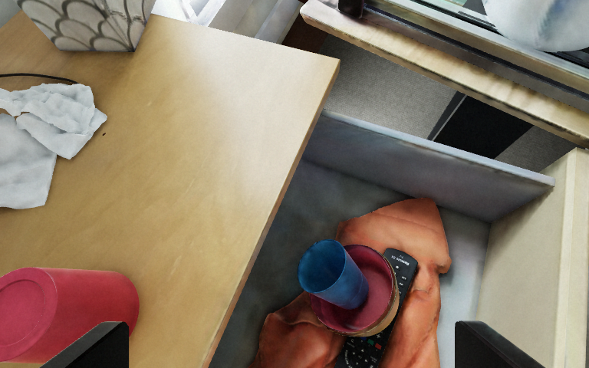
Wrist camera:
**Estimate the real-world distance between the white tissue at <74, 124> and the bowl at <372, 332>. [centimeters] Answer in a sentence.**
The real-world distance between the white tissue at <74, 124> and the bowl at <372, 332> is approximately 43 centimeters.

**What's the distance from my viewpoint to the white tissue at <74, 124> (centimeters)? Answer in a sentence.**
Relative to the camera, the white tissue at <74, 124> sits at a depth of 35 centimeters.

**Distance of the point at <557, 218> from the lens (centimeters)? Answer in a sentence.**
The point at <557, 218> has a depth from the camera of 36 centimeters.

